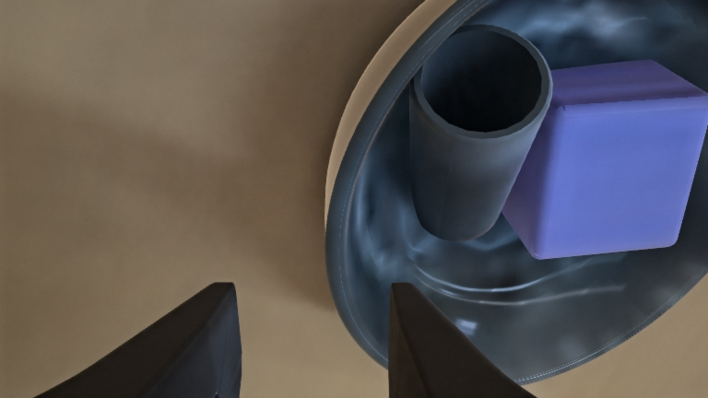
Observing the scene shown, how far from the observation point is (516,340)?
147mm

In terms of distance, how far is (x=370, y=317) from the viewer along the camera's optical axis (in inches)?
4.89

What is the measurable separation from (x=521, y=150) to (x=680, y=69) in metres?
0.05

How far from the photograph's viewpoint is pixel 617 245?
0.13 m

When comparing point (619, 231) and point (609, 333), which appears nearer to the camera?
point (619, 231)

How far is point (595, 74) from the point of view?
126 millimetres

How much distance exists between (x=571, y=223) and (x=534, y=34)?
3.3 centimetres

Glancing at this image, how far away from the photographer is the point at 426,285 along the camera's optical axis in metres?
0.14

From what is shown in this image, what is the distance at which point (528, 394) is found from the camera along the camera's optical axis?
0.181 feet

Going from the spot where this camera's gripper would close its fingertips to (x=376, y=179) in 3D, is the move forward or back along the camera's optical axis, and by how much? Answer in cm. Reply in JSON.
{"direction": "forward", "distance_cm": 2.9}

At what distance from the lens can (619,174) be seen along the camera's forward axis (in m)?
0.12

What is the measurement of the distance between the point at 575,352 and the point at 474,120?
5.6 centimetres

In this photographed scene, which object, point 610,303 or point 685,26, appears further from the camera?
point 610,303

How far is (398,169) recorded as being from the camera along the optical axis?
0.13 metres

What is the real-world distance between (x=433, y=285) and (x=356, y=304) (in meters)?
0.03

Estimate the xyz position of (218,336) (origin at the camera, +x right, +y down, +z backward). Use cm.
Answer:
(-1.5, 1.5, -8.0)

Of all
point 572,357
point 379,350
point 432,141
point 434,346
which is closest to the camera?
point 434,346

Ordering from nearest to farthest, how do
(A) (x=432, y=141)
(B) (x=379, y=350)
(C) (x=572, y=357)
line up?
(A) (x=432, y=141) < (B) (x=379, y=350) < (C) (x=572, y=357)

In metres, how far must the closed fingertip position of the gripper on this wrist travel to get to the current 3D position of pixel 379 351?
0.03

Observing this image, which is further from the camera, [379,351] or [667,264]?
[667,264]

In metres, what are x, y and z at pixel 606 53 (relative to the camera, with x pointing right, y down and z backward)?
(0.046, -0.026, -0.130)

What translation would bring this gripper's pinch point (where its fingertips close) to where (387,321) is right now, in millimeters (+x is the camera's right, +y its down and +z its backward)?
(11, 6, -35)

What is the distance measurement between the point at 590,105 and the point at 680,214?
30 mm

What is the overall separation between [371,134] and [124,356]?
4.9 cm

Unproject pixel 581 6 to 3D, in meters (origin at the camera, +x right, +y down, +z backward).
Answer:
(0.039, -0.033, -0.122)

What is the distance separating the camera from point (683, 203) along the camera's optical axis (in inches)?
5.00
